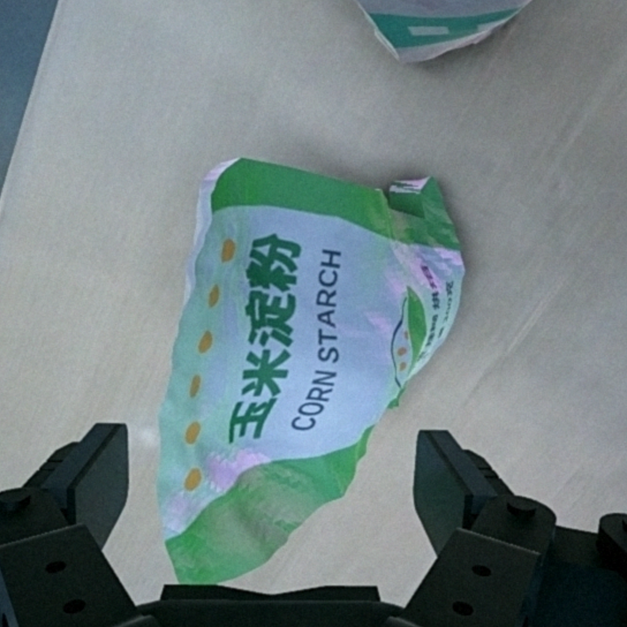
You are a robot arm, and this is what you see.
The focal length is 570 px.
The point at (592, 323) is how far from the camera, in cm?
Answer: 34.6 cm
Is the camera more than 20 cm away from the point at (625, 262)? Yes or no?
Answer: yes
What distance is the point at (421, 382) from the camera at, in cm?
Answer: 36.1 cm
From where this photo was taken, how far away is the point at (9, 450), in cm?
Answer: 38.2 cm
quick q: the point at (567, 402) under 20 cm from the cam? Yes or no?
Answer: no
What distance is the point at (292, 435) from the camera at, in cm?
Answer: 25.3 cm
